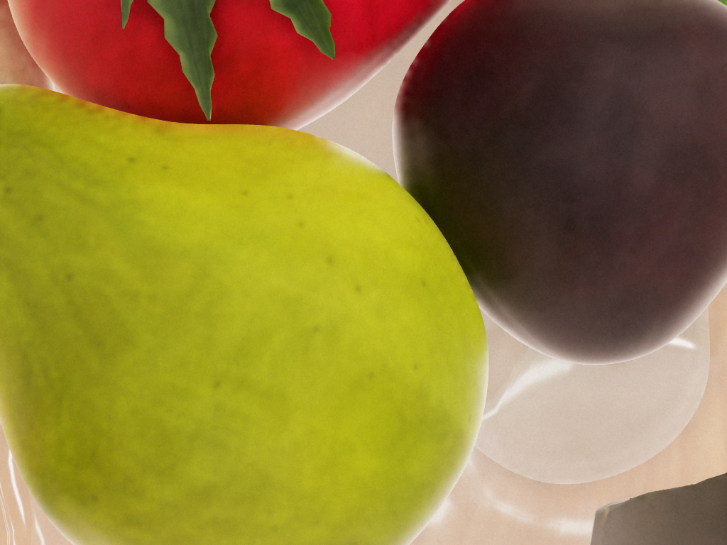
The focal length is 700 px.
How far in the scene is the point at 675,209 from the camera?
0.293 feet

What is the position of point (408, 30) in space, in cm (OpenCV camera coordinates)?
(0.7, -3.8, 11.1)

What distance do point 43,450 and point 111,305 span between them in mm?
19

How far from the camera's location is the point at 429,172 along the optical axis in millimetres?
102

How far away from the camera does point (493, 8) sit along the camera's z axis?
97mm

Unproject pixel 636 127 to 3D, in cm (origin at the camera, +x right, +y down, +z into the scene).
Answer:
(3.3, -1.8, 8.6)

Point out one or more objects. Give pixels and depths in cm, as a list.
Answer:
- food [196, 52]: 7.4 cm

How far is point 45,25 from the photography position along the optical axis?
99 millimetres

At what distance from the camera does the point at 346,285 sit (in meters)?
0.081

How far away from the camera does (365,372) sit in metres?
0.079

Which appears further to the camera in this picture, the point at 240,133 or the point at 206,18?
the point at 240,133

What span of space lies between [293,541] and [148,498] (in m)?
0.017

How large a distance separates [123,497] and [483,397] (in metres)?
0.047

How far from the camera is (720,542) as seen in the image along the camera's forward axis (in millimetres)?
63

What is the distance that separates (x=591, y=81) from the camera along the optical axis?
86 mm

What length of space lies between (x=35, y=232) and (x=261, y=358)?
0.030 metres
